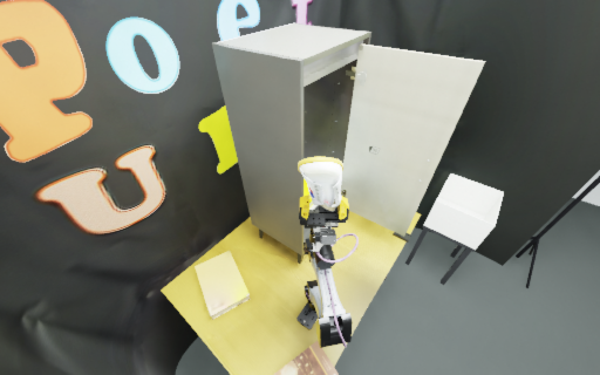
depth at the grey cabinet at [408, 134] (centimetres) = 88.4
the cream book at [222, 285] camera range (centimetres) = 110.3
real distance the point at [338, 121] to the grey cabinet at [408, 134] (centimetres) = 30.1
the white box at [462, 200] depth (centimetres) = 178.6
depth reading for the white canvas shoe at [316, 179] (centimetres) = 52.5
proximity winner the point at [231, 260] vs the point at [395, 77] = point at [395, 77]
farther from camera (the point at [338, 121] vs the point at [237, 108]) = point at [338, 121]
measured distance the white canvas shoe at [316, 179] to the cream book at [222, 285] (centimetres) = 83.0
